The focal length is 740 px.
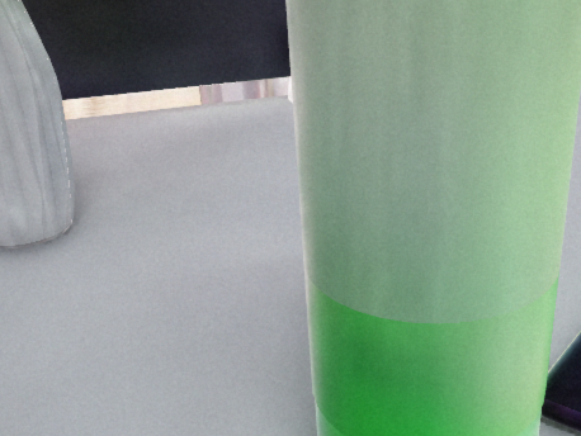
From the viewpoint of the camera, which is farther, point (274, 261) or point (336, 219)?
point (274, 261)

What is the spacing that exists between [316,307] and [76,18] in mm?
415

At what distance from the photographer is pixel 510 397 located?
0.539 feet

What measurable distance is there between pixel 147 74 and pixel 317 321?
0.417 m

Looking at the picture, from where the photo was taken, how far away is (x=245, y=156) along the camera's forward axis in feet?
1.619

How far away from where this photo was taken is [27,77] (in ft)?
1.178

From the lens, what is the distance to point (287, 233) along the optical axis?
38.7 cm

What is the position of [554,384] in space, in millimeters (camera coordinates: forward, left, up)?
(237, -89, -56)

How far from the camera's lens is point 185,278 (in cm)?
35.2

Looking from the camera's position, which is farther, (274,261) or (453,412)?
(274,261)

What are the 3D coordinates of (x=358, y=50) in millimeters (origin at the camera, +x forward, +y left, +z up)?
(134, -13, 30)

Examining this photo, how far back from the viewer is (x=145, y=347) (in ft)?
0.994

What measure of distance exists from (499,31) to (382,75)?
0.022m

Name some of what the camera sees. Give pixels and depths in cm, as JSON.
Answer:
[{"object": "green drink bottle", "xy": [401, 66], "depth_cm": 13.1}]

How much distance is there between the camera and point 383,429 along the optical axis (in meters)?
0.168

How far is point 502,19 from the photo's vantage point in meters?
0.126

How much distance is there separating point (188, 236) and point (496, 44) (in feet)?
0.921
